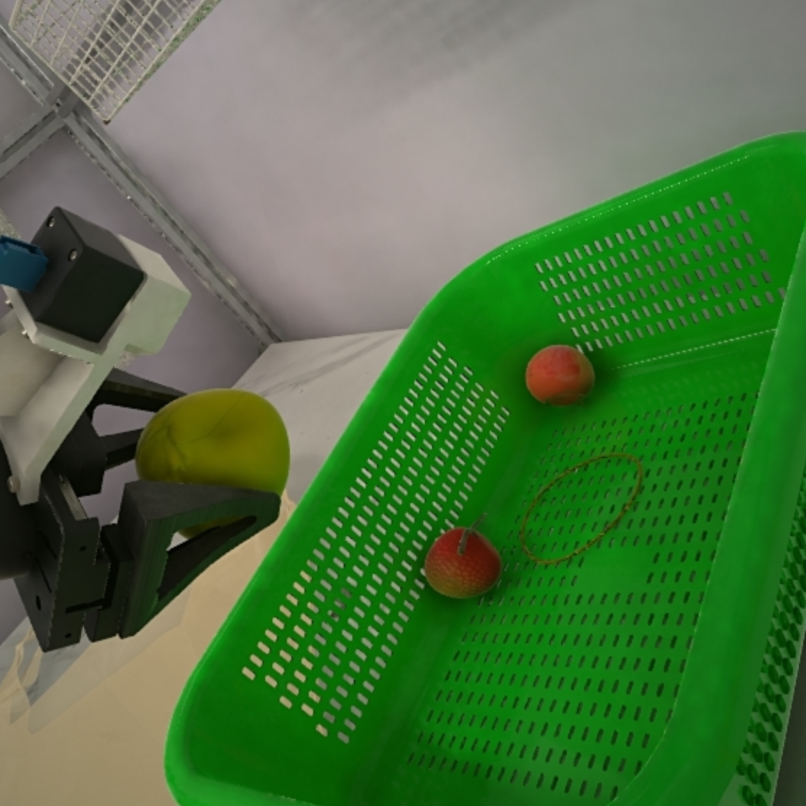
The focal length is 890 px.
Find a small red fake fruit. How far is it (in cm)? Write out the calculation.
Position in the image: (463, 571)
Opposite edges: (424, 572), (496, 549)
Size in the image = √((496 - 424)² + (572 - 549)²) = 76 px
Physical size ≈ 4.1 cm
Distance = focal length · physical size / size in the image = 890 · 4.1 / 76 = 48.0 cm
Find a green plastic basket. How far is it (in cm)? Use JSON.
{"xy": [225, 725], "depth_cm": 40.5}
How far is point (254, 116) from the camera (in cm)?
81.3
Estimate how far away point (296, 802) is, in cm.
30.7
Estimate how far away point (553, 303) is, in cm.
55.5
